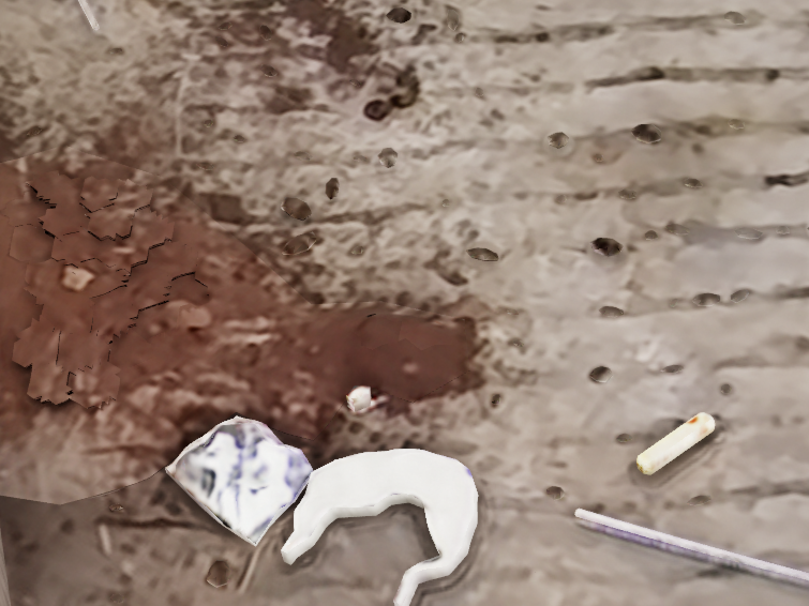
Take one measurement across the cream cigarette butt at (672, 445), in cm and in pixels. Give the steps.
Physical size ≈ 3.3 cm
Edges: (638, 469), (712, 417)
Size in pixels = √((712 − 638)² + (469 − 417)²) = 90 px
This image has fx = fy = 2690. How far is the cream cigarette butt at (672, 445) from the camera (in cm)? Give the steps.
Depth = focal length × physical size / size in pixels = 2690 × 3.3 / 90 = 98.6 cm
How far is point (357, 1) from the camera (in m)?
1.075
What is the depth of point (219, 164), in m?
1.029
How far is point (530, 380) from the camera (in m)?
0.964
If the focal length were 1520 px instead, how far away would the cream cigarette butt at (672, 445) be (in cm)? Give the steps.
Depth = focal length × physical size / size in pixels = 1520 × 3.3 / 90 = 55.7 cm
